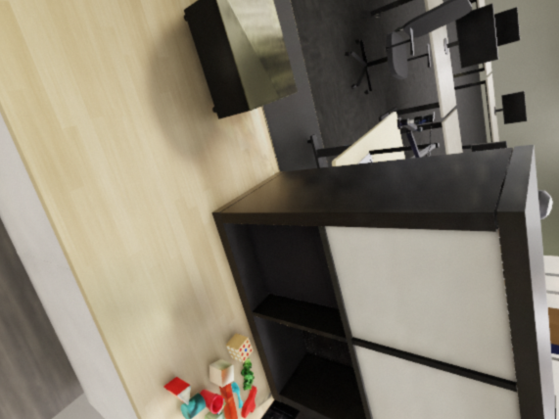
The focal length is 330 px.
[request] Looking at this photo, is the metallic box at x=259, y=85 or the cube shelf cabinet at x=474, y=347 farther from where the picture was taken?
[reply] the metallic box
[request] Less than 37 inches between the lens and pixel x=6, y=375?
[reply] no
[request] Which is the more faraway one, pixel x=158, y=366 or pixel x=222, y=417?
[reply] pixel x=222, y=417
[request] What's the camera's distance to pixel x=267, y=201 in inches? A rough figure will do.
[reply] 40 inches
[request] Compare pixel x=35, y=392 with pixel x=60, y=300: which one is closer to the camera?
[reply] pixel x=60, y=300
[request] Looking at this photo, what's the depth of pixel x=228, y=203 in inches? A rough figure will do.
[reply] 44 inches
